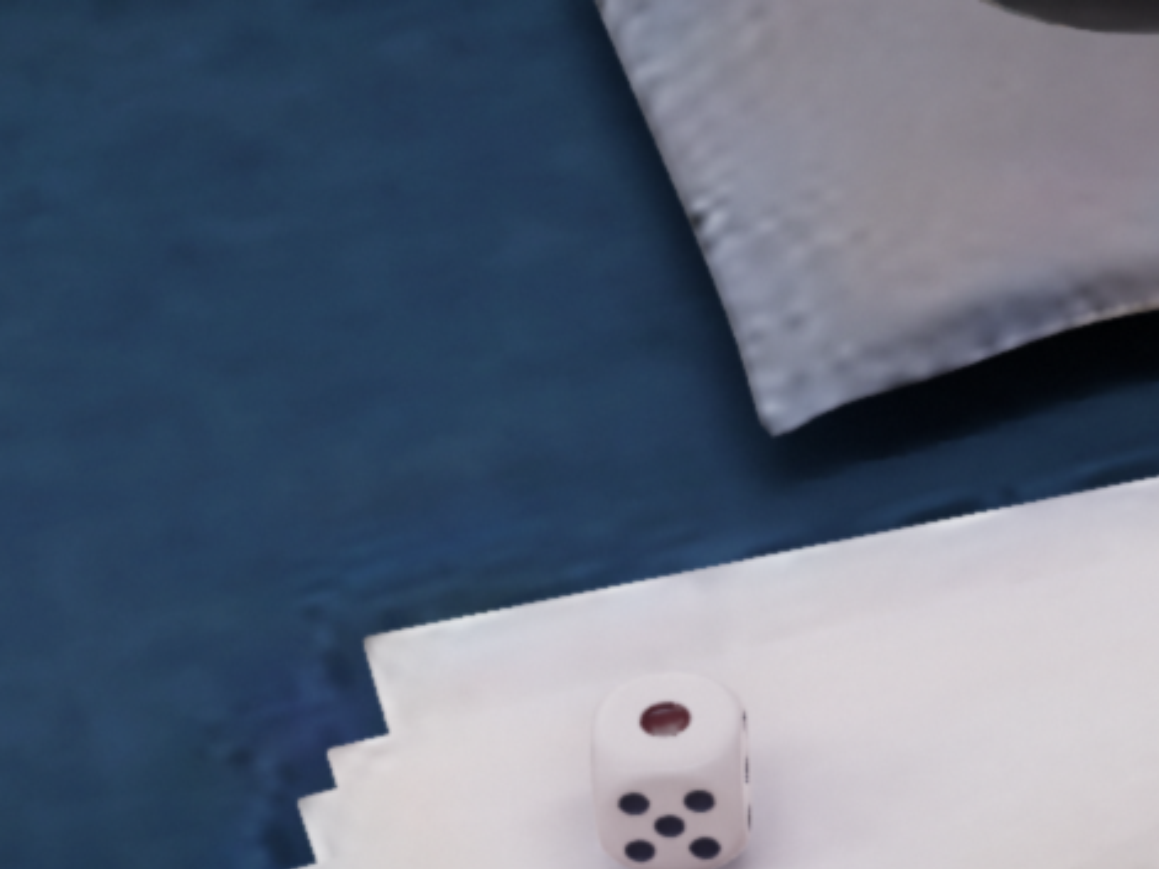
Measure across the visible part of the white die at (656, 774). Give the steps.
Real size ~ 1.9 cm
Endpoints: (591, 774), (749, 774)
Apparent size = 749 - 591 = 158 px
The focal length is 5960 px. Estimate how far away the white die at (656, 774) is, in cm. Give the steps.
Distance from the camera = focal length * real size / apparent size = 5960 * 1.9 / 158 = 71.7 cm
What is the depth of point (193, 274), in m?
0.805
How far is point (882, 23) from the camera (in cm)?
80.2
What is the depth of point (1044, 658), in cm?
73.3
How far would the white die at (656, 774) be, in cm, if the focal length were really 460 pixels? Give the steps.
Distance from the camera = focal length * real size / apparent size = 460 * 1.9 / 158 = 5.5 cm
